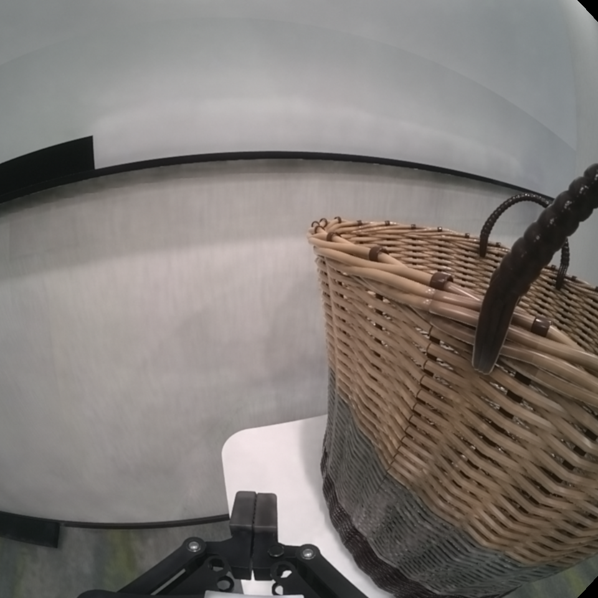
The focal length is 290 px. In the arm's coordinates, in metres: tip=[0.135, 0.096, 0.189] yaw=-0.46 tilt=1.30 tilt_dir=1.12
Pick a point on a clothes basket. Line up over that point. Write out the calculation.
Clothes basket: at (386, 461)
Going straight down, the gripper lands at: (274, 586)
Offset right in the image: about 0.077 m
Offset up in the image: about 0.046 m
Image right, in the arm's axes = (cos(yaw), sin(yaw)) = (cos(-0.46), sin(-0.46)) = (0.896, -0.444)
Image up, in the arm's axes = (-sin(yaw), cos(yaw)) = (0.444, 0.896)
Move = offset right * image right + offset up * image up = 0.077 * (0.896, -0.444) + 0.046 * (0.444, 0.896) = (0.089, 0.007) m
New position = tip + move = (0.135, 0.096) + (0.089, 0.007) = (0.224, 0.103) m
Distance to move = sqrt(0.089^2 + 0.007^2) = 0.089 m
Lined up already (within 0.02 m)? 0.089 >= 0.02, so no
